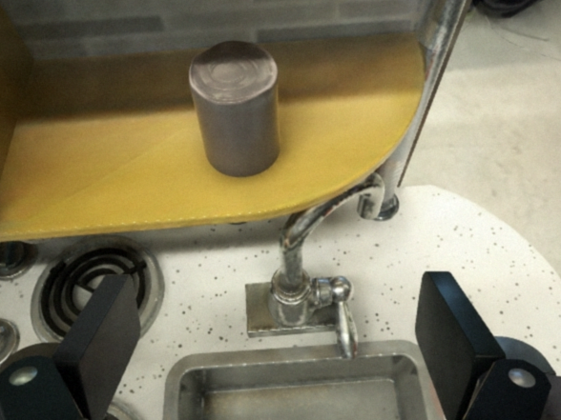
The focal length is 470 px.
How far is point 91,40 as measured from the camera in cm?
31.3

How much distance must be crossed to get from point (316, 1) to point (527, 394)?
27.2cm

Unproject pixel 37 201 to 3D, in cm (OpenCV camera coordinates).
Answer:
(-13.5, -0.5, 26.4)

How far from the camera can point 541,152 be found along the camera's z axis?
4.110 feet

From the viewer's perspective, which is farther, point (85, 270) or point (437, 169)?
point (437, 169)

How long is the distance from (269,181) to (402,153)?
0.670 feet

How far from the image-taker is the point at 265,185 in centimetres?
26.4

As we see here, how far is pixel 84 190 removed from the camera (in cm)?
26.6

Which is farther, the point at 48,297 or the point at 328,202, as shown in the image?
the point at 48,297

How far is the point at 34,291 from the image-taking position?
0.488m

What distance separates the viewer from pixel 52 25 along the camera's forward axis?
0.988 feet

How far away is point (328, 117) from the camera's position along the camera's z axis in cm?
28.7

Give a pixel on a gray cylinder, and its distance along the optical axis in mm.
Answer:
(251, 80), 221 mm

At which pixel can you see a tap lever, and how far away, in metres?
(338,292), 0.436 metres

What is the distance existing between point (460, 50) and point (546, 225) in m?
0.627

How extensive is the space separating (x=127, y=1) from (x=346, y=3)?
13.8 cm

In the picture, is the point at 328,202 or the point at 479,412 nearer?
the point at 479,412

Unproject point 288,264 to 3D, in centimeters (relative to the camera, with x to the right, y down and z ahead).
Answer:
(0.6, 4.2, 36.2)

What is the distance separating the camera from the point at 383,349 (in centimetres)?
45.9
